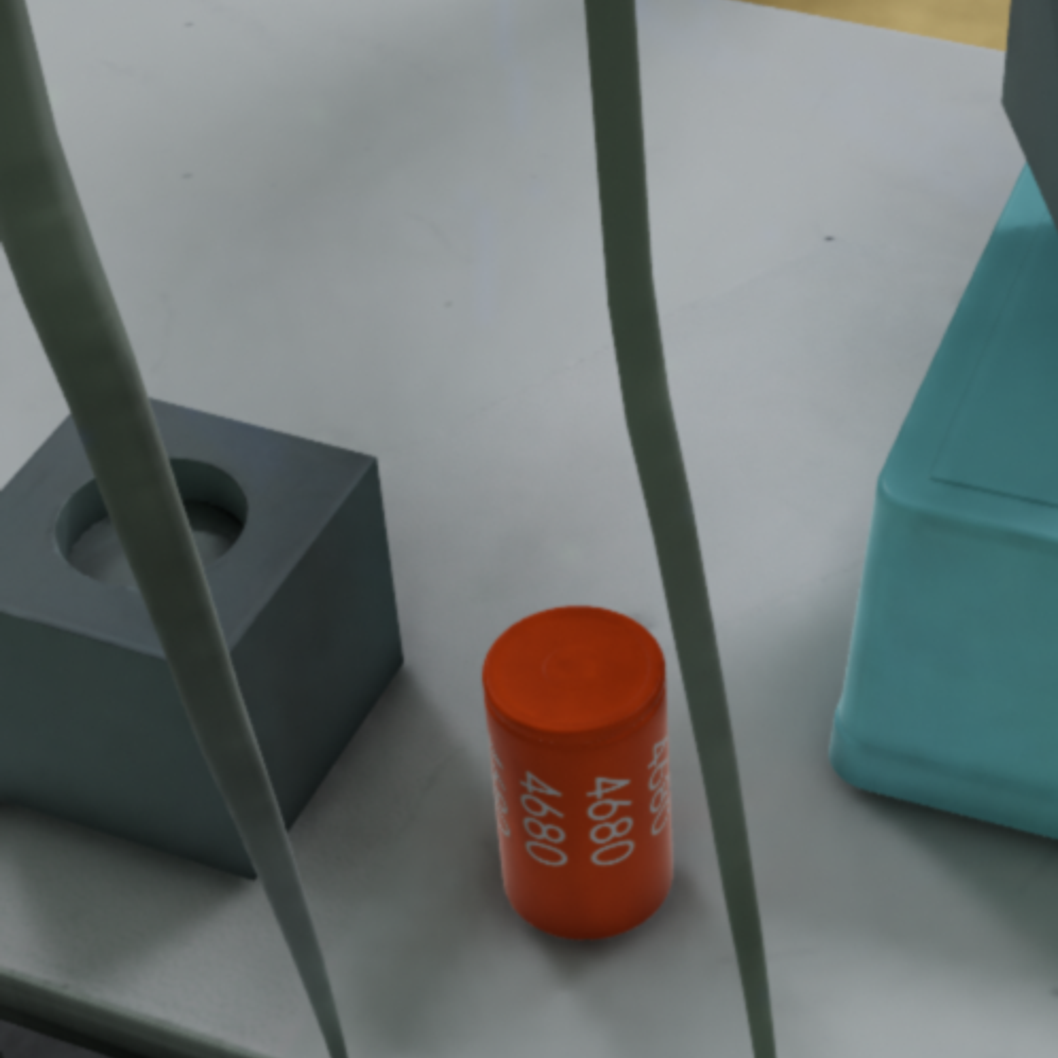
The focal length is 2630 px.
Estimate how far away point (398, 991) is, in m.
0.69
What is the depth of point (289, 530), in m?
0.70
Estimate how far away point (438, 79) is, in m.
1.01
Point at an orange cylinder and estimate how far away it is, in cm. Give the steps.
Location: (604, 780)
Edge pixels: (571, 605), (584, 938)
Size in the image = sqrt((584 - 571)**2 + (938 - 605)**2) = 333 px
True size ~ 9.0 cm
Depth = focal length * true size / size in the image = 2630 * 9.0 / 333 = 71.1 cm
